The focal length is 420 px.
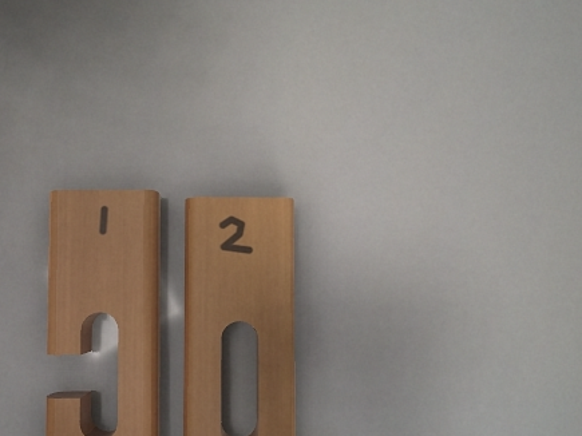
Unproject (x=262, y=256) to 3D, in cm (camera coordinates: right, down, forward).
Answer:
(-0.8, 1.1, 10.2)

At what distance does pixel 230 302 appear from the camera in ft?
0.322

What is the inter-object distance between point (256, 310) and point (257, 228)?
2.0cm

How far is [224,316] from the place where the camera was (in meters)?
0.097

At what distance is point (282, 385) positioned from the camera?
96 mm

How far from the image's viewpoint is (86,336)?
94 millimetres

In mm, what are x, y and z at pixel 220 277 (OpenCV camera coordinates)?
(-18, 16, 99)

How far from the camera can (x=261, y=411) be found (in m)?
0.094

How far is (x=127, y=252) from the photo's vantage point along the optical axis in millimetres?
97

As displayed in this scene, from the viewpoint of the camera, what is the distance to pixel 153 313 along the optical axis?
9.6cm

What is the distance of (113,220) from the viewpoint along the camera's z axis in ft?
0.322

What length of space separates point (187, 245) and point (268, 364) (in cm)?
3.5

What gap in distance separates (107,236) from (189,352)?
0.115 ft

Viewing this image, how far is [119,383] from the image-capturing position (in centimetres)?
9.0

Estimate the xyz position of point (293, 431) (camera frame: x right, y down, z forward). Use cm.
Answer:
(0.0, 5.3, 9.5)
